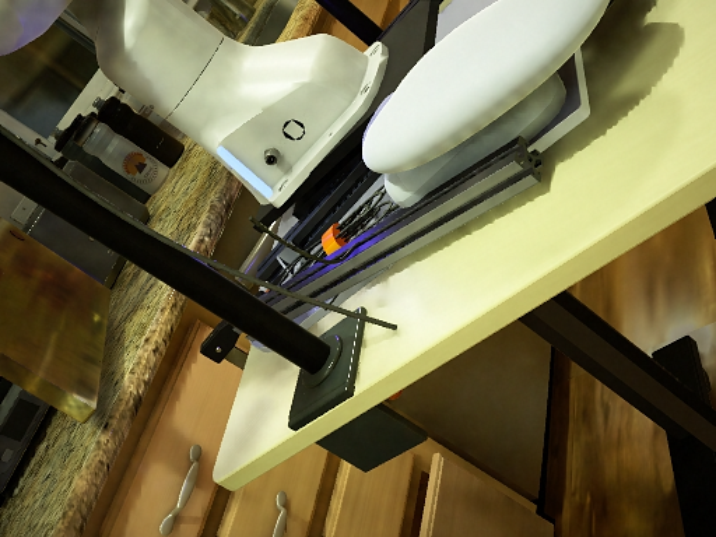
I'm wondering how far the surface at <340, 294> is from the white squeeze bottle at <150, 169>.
About 1.18 m.
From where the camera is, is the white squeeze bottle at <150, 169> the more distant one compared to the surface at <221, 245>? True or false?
True.
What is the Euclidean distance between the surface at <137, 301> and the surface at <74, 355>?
About 0.29 m.
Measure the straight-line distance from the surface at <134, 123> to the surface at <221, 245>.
About 0.69 m.
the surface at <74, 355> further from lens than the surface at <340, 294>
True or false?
True.
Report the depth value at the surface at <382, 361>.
About 0.61 m.
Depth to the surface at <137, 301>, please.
About 1.26 m.
